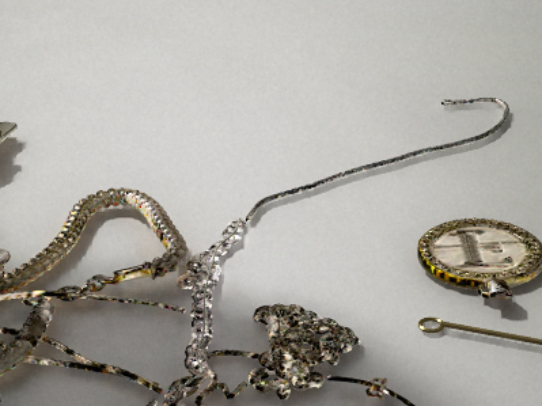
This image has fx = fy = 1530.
### Please identify which of the surface at <204, 253> and the silver necklace located at <186, 380> is nearest the camera.
The silver necklace located at <186, 380>

### Is it the surface at <45, 126> or the round gold pendant located at <500, 266> that's farther from the camera?
The surface at <45, 126>

### What is the direct line distance between the surface at <360, 117> and the bracelet located at <31, 270>?
102 millimeters

### From the round gold pendant located at <500, 266>, how far is the jewellery located at <296, 336>?
47 millimeters

### Along the viewing direction, how far away is the bracelet located at <31, 270>?
307 millimeters

### I need to know: is the surface at <526, 139> nearer the camera than the jewellery located at <296, 336> is?
No

### Depth reading at the surface at <472, 7>?
435 millimeters

### Nearer to camera: the surface at <166, 284>, or the surface at <360, 117>?
The surface at <166, 284>

